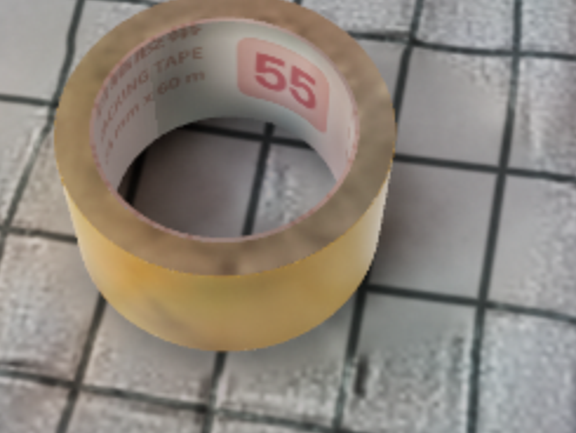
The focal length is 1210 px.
Distance of the yellow tape roll at pixel (158, 269) relative to pixel (349, 121)? Tell me briefly.
Answer: Looks like 73 millimeters.
Has pixel (116, 307) got more than 170 millimeters of space between it and the camera? Return a boolean.
Answer: True
Give the depth of the yellow tape roll at pixel (158, 269) relative to the camera. Tell me briefly.
Answer: Roughly 312 millimeters from the viewpoint.
what depth is pixel (499, 417) at
Answer in a sentence.
Answer: I'd estimate 346 millimeters.
